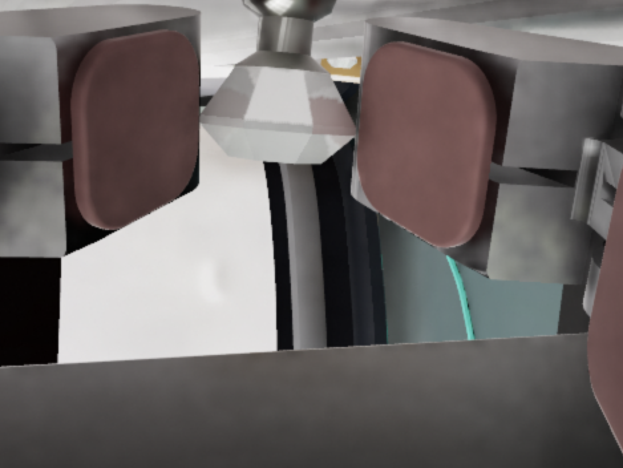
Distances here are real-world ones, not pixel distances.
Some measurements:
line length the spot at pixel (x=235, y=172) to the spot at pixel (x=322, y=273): 21.4 centimetres
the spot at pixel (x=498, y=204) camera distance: 10.9 centimetres
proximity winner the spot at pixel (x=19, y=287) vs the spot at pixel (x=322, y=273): the spot at pixel (x=19, y=287)
